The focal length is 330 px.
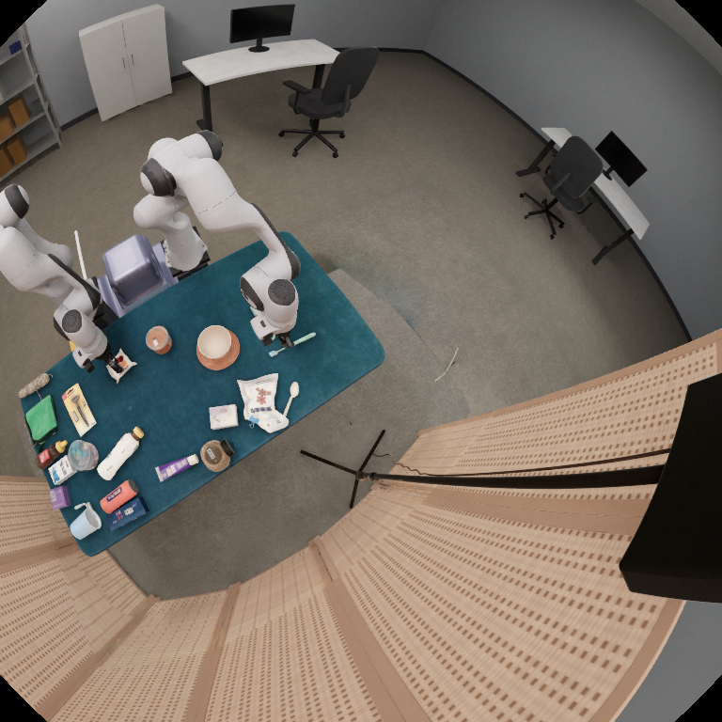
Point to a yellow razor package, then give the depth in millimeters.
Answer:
(86,423), 882 millimeters

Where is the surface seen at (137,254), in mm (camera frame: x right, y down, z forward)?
(-932, -445, 1107)

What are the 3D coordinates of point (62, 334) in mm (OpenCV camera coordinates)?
(-867, -78, 678)

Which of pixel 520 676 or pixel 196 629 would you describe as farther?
pixel 196 629

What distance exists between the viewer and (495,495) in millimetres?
757

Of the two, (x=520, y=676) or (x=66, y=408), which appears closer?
(x=520, y=676)

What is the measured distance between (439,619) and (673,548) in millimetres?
495

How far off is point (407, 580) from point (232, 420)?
0.717 meters

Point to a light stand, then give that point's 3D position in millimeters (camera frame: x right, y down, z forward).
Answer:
(682,516), at (269, 130, 158)

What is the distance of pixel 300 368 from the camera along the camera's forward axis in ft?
3.801

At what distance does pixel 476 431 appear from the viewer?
123.9cm

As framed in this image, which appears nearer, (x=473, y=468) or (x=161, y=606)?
(x=473, y=468)

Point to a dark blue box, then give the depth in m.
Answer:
[133,512], 0.826 m

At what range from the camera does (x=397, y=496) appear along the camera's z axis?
4.416 feet

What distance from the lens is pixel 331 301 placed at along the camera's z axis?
4.167ft

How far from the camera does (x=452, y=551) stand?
0.681m

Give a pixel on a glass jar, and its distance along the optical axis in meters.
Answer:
(212, 462), 0.926 meters

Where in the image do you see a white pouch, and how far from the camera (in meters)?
(261, 405), 1.054 meters

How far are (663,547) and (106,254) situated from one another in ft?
5.684

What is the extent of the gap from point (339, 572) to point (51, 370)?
4.480ft

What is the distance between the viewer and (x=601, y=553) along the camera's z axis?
0.349 metres

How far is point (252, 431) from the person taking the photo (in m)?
1.051
